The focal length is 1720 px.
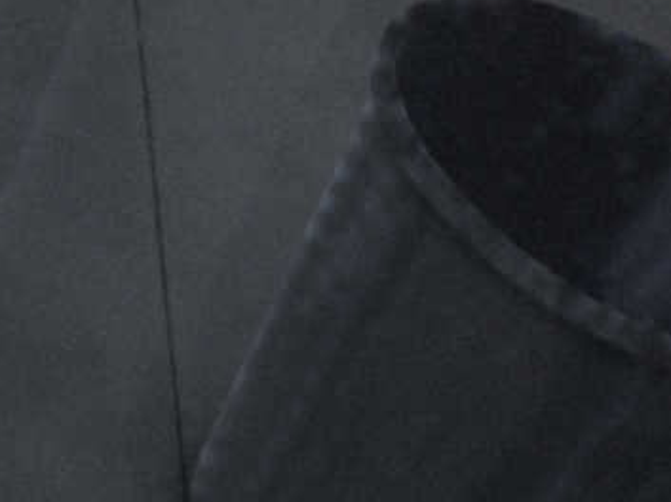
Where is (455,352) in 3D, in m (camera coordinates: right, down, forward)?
(0.043, 0.037, 0.622)

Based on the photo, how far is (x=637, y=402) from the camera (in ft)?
2.003

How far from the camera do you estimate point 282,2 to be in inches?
46.49

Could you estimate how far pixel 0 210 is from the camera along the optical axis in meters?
0.891

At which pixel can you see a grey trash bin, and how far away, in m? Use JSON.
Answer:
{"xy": [521, 208], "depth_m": 0.811}

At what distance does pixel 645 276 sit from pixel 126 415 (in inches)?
9.96

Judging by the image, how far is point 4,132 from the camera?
0.941 metres

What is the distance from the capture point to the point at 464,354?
0.620 metres

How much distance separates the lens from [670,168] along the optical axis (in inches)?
30.73

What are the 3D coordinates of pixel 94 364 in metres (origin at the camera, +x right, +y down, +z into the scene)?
(-0.116, 0.054, 0.833)

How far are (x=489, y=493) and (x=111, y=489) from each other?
205 millimetres

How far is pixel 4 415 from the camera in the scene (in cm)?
78.4

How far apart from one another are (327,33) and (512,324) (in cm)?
60.2

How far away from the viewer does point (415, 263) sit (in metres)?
0.623
